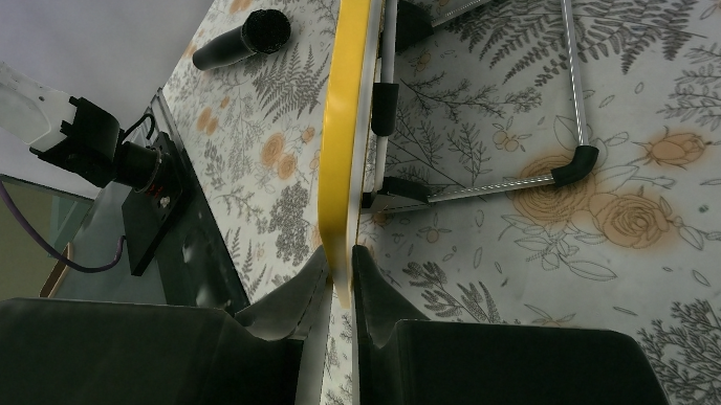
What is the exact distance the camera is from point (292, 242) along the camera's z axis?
1.149 feet

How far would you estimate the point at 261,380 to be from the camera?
0.04 metres

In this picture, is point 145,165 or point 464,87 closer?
point 464,87

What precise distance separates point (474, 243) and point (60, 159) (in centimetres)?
50.4

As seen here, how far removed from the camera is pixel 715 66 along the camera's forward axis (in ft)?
0.62

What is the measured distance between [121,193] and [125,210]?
4.49 inches

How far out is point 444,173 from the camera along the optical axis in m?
0.27

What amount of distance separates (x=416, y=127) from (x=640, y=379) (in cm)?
27.9

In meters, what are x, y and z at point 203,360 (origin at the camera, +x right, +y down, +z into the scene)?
(-0.012, 0.012, 0.028)

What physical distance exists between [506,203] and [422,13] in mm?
171

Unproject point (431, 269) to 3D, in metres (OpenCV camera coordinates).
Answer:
(0.046, 0.043, 0.253)

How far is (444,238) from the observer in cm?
25.4

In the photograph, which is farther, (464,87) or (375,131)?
(464,87)

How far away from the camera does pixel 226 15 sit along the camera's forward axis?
25.38 inches

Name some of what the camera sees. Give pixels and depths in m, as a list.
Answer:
- black microphone (223, 48): 0.508 m
- whiteboard stand (399, 195): 0.248 m

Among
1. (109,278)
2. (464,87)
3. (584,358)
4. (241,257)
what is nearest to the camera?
(584,358)

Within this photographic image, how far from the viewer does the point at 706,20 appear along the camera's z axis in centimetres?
19.8

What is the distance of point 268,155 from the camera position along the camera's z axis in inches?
16.60
